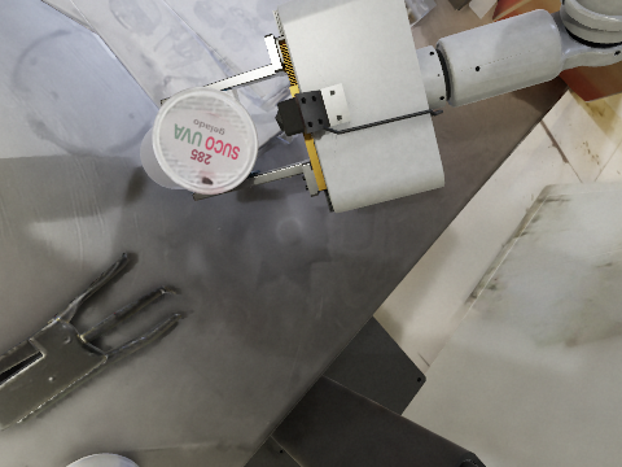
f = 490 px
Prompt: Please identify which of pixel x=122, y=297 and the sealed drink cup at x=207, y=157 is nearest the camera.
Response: the sealed drink cup at x=207, y=157

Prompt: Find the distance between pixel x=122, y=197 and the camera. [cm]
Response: 47.0 cm

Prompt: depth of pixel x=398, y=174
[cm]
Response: 36.7 cm

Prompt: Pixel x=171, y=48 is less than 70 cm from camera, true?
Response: yes

